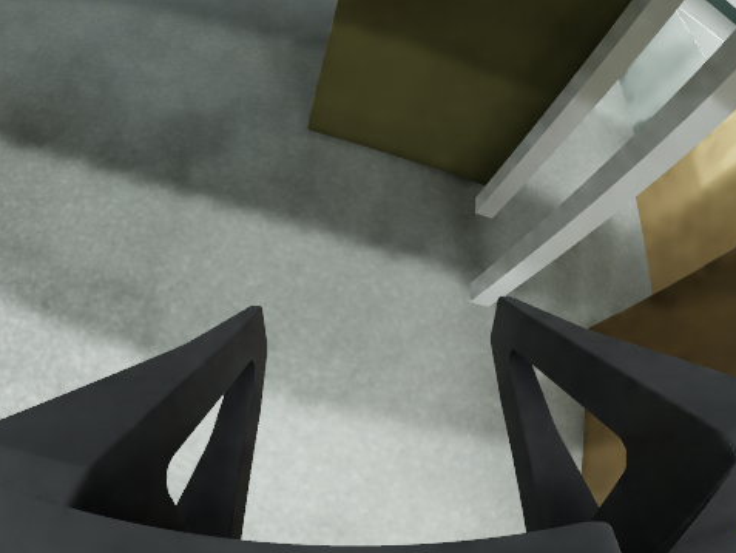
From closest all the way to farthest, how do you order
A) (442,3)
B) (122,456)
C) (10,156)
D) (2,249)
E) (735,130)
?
1. (122,456)
2. (442,3)
3. (2,249)
4. (10,156)
5. (735,130)

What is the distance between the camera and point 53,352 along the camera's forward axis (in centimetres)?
58.8

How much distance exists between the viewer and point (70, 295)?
630 millimetres

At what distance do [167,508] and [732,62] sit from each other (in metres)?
0.50

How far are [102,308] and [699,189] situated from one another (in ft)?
4.12

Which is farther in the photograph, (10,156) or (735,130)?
(735,130)

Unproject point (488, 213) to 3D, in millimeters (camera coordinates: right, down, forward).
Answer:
(249, -127, 902)

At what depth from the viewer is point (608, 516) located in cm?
5.5

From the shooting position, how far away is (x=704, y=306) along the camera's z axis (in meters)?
0.57

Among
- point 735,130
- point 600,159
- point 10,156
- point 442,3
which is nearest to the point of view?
point 442,3

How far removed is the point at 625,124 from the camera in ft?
4.05

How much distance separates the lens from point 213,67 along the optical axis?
0.89m

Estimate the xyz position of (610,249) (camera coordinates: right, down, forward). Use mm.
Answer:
(585, -57, 982)

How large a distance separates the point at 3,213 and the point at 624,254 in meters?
1.35

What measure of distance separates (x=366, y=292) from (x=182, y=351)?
703mm

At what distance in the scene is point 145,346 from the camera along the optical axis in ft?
2.10

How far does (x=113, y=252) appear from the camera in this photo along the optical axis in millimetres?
678

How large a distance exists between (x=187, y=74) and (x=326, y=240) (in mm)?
496

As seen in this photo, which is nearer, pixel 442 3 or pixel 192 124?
pixel 442 3

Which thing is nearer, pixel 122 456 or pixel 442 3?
pixel 122 456

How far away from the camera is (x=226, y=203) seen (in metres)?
0.77

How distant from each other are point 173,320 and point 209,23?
0.75m

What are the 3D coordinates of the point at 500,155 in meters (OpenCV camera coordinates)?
(0.265, -0.237, 0.846)
